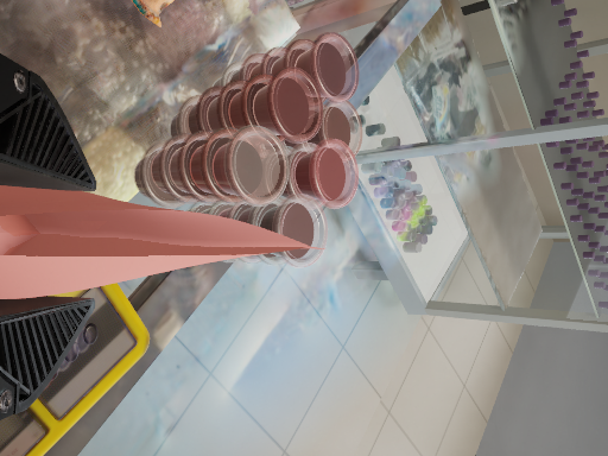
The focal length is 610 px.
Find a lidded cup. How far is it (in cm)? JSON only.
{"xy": [295, 121], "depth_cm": 38.1}
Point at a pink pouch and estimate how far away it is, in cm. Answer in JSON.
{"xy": [71, 246], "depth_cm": 24.5}
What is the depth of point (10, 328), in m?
0.14
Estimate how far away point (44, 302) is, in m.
0.17
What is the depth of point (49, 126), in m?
0.16
